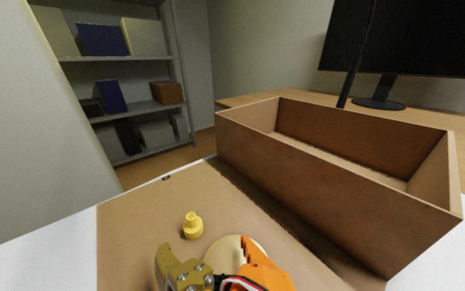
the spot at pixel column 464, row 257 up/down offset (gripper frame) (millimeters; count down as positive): +31
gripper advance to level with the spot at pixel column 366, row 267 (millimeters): 7
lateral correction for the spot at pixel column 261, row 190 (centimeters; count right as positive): +5.5
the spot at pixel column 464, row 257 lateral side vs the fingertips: right
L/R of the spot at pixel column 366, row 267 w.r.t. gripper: right
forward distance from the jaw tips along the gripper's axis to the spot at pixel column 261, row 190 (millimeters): 100
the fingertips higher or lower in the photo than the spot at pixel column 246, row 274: higher
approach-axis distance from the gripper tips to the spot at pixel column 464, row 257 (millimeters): 15
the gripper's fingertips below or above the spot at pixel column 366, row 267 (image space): above
